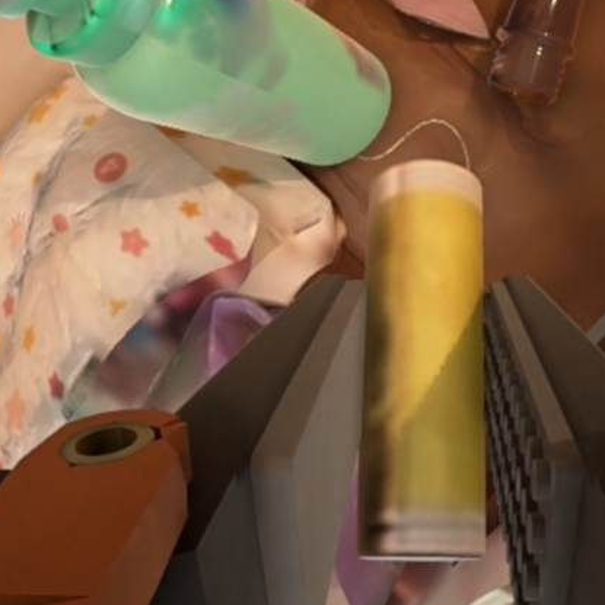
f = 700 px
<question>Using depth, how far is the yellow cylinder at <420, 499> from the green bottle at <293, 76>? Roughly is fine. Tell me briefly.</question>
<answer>Looks like 0.17 m.</answer>
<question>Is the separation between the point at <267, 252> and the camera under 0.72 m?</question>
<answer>yes</answer>
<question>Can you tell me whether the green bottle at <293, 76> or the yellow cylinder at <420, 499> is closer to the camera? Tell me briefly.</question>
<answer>Going with the yellow cylinder.</answer>
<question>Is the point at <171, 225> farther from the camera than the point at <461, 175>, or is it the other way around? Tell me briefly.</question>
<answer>Probably the point at <171, 225>.</answer>
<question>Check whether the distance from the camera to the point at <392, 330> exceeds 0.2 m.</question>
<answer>no</answer>
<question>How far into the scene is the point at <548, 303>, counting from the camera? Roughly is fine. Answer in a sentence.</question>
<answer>I'd estimate 0.09 m.</answer>
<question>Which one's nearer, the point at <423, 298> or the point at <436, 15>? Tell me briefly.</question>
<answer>Closer: the point at <423, 298></answer>
